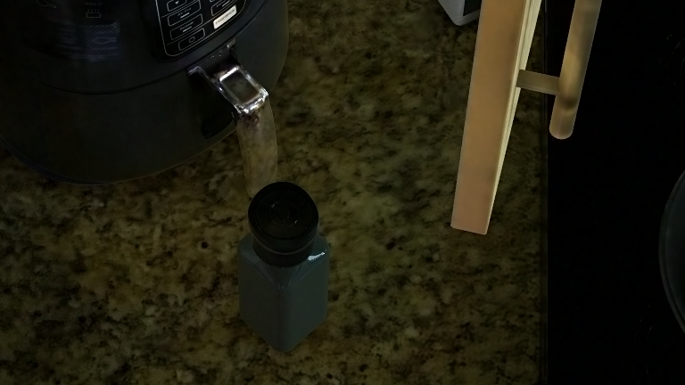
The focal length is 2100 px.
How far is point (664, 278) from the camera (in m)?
1.629
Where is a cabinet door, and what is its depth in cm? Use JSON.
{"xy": [500, 76], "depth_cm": 96.8}
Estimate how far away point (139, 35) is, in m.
1.581
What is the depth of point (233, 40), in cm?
165.7
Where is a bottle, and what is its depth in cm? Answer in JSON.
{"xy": [284, 266], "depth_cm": 159.4}
